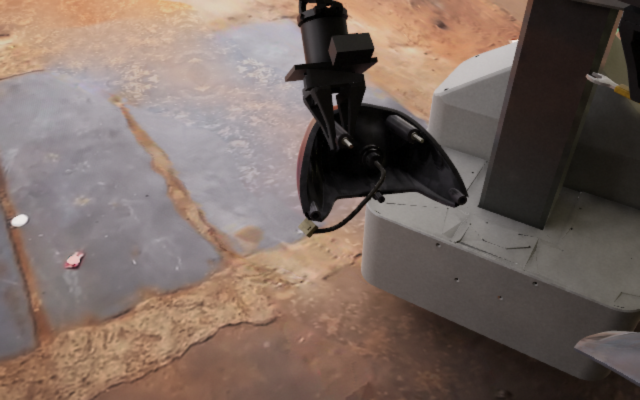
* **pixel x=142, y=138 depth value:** 5.6 feet
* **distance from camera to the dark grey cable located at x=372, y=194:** 2.3 feet
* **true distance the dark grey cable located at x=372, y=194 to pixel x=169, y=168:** 3.4 feet
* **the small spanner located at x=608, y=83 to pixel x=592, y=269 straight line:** 1.6 feet
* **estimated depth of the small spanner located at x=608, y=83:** 1.8 feet
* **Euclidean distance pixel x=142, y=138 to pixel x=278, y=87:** 1.6 feet
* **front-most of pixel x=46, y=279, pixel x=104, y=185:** pixel x=46, y=279
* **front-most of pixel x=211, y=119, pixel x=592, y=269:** pixel x=592, y=269
